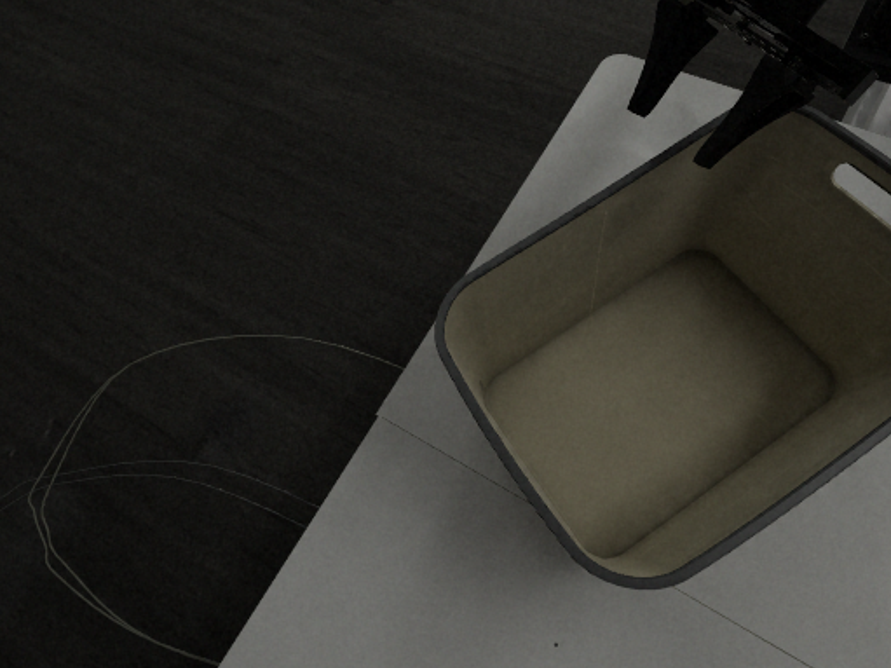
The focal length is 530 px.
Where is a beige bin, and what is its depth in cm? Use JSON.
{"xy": [700, 405], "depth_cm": 55.7}
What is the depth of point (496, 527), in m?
0.54
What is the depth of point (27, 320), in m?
1.59
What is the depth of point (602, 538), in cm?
52.2
